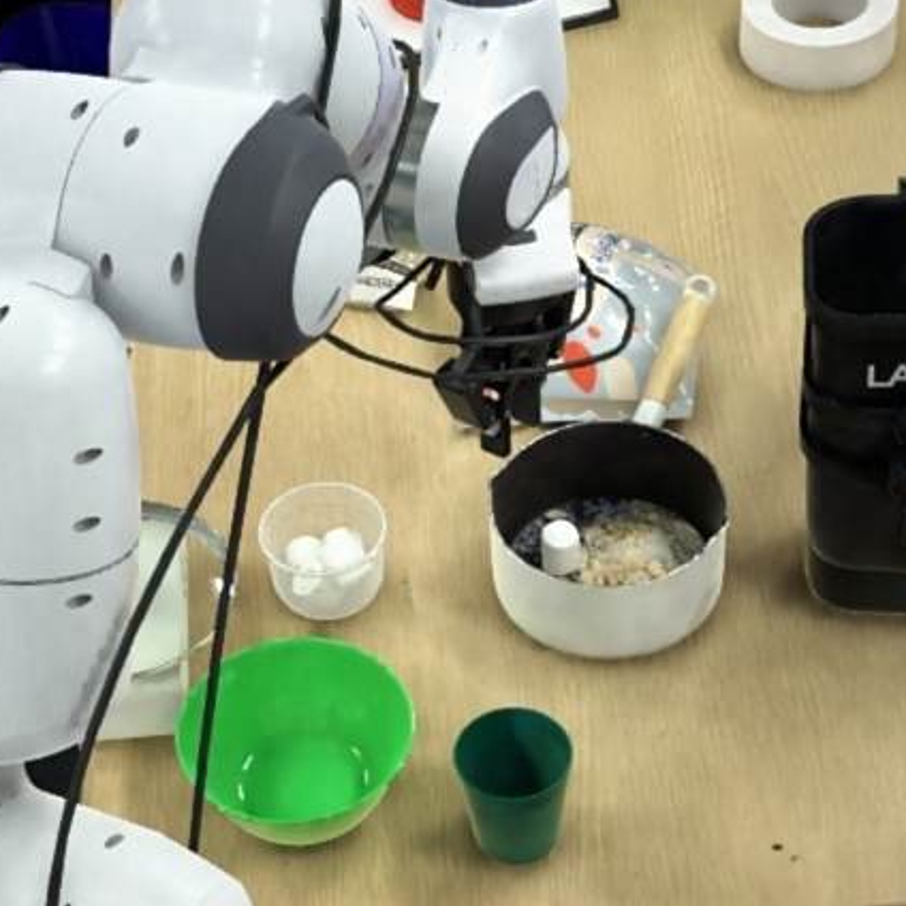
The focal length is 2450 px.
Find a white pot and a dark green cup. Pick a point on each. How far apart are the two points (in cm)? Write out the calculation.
White pot: pixel (601, 607), depth ≈ 165.8 cm
Dark green cup: pixel (522, 746), depth ≈ 159.5 cm
Gap in the image plane ≈ 10.7 cm
Depth gap = 165.8 - 159.5 = 6.3 cm
Straight-line distance = √(gap in the image plane² + depth gap²) = √(10.7² + 6.3²) = 12.4 cm
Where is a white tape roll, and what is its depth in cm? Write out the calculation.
Position in the image: (798, 56)
Edge pixels: (741, 24), (894, 24)
Apparent size = 894 - 741 = 153 px
Physical size ≈ 12.9 cm
Depth = focal length · physical size / apparent size = 2450 · 12.9 / 153 = 206.6 cm
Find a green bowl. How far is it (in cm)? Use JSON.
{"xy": [287, 755], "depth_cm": 167.3}
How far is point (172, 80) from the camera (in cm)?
107.2
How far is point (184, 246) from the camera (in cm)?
100.9
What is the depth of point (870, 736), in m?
1.636
